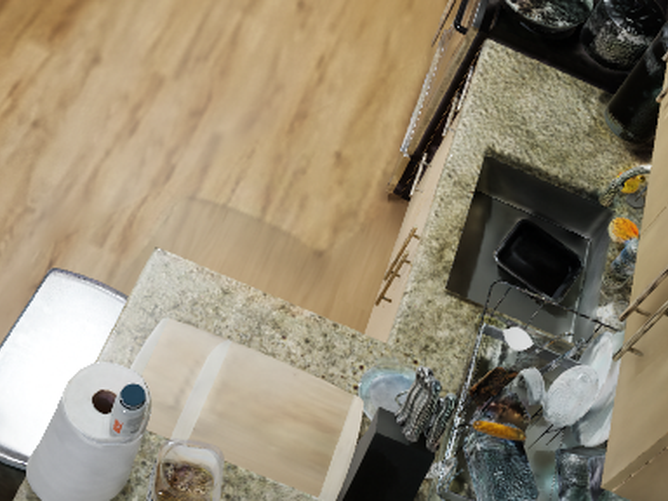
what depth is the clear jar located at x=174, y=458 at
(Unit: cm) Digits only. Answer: 205
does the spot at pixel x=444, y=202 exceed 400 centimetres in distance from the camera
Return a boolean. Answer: False
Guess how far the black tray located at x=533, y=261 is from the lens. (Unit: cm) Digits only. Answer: 295
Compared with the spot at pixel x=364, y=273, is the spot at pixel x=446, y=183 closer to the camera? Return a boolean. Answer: True
